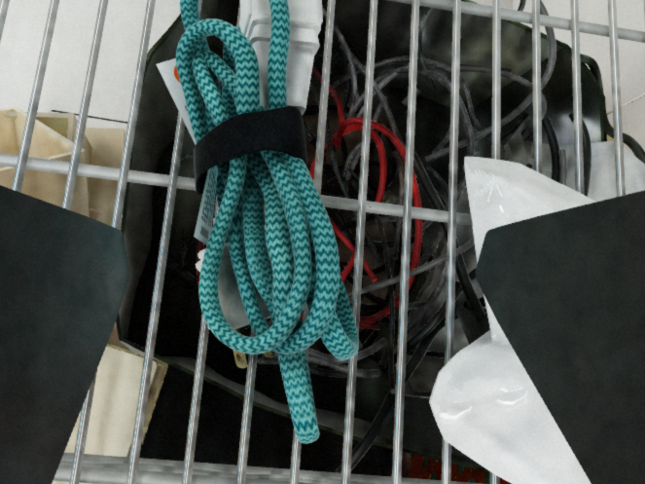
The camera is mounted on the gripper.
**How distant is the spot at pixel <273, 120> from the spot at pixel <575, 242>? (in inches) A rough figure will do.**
roughly 4 in

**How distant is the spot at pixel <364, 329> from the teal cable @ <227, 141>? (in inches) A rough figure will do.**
roughly 11 in

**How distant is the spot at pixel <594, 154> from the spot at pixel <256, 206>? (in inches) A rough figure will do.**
roughly 10 in

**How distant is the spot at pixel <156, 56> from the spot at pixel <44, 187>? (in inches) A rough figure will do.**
roughly 5 in

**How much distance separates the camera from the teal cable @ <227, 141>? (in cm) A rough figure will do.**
roughly 17 cm

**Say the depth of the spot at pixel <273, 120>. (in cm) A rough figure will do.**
roughly 17 cm

